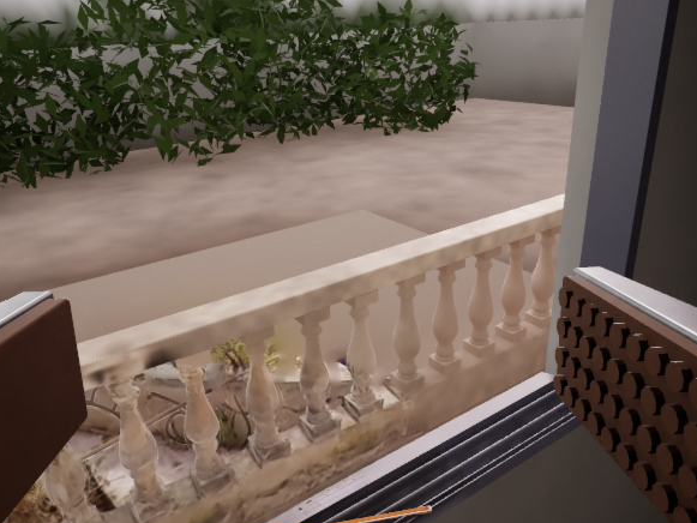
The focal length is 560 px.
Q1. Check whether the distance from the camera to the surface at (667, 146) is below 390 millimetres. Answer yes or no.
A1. no

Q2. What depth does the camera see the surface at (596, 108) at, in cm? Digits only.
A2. 87.1

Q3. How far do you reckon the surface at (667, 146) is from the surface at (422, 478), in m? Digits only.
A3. 0.605

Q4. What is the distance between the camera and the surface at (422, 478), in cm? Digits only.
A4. 83.7

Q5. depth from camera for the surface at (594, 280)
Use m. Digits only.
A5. 0.082

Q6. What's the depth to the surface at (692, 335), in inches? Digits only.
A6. 2.4

